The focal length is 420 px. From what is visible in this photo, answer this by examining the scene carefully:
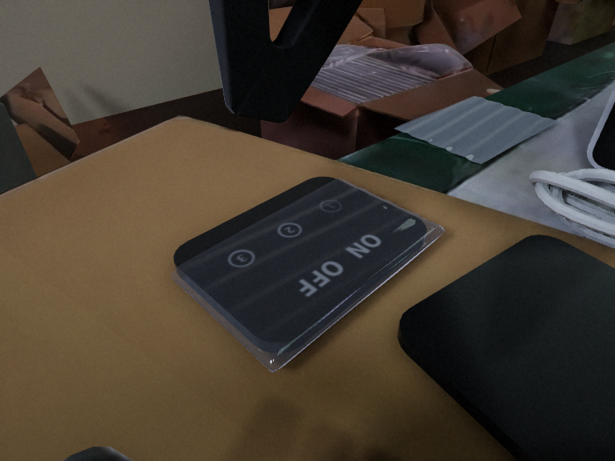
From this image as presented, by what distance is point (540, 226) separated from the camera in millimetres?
179

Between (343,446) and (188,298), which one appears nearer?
(343,446)

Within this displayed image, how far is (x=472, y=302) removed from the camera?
0.137 metres

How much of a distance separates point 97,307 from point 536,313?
0.145 metres

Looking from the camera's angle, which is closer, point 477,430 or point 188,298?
point 477,430

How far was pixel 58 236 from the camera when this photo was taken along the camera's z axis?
0.173 meters

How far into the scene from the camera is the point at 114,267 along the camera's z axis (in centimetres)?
15.8

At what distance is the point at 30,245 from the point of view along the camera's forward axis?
6.62 inches

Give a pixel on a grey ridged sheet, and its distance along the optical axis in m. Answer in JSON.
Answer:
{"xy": [478, 136], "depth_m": 0.256}

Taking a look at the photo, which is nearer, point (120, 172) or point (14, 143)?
point (120, 172)

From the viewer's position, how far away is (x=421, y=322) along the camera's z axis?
0.428ft

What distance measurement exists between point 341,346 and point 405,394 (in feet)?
0.076

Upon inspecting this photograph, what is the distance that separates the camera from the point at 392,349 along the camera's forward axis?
0.129m

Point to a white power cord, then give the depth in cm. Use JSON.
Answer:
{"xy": [595, 226], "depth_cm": 16.1}

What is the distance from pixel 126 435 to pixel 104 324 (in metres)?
0.041

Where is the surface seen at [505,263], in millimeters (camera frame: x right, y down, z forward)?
(72, 12, 152)

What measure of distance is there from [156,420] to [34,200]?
137 mm

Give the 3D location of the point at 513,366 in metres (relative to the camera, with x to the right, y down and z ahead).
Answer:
(0.058, 0.038, 0.118)

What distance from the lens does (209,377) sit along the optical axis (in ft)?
0.397
